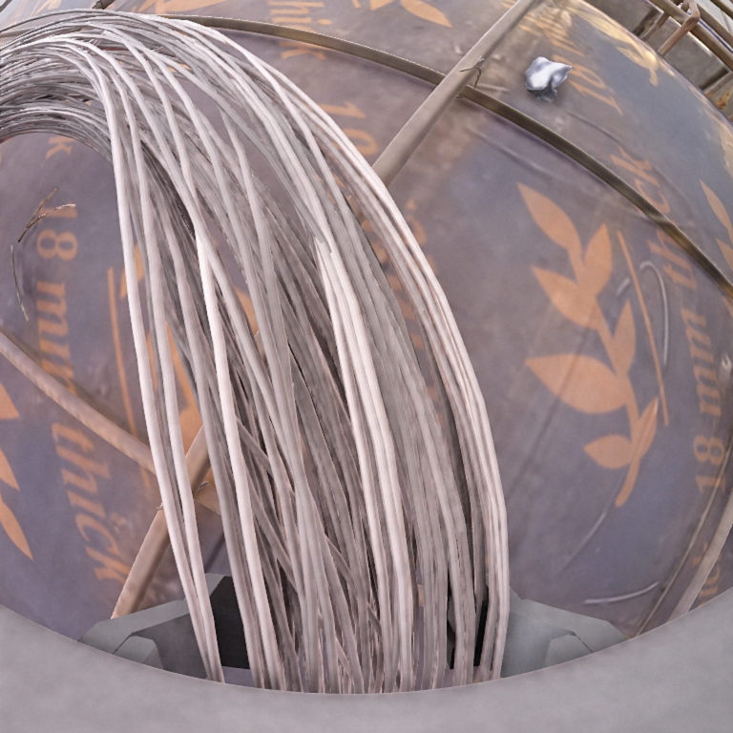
Judging by depth only, is the wire coil at (382,377) nearer to the viewer than the spot at (570,596)? -> Yes.
Estimate the distance that separates the spot at (471,327) and the spot at (663,511). (Unit: centimeters) Answer in a sentence. -> The straight-line distance between the spot at (471,327) and the spot at (663,511) is 16.9 centimetres.
Distance from camera to the spot at (533,462) minus distance to the spot at (444,312): what is it (centimeters)? Answer in a sentence. -> Relative to the camera, the spot at (533,462) is deeper than the spot at (444,312) by 10.0 centimetres.
Depth of the small crumpled scrap at (538,80) from the viewer (centimeters)? Answer in a sentence. -> In this image, the depth of the small crumpled scrap at (538,80) is roughly 16.6 centimetres.
How far is the small crumpled scrap at (538,80) located from the wire coil at (382,377) (centimeters)? Answer in a sentence. -> A string stretched from the small crumpled scrap at (538,80) to the wire coil at (382,377) would measure 23.5 centimetres.
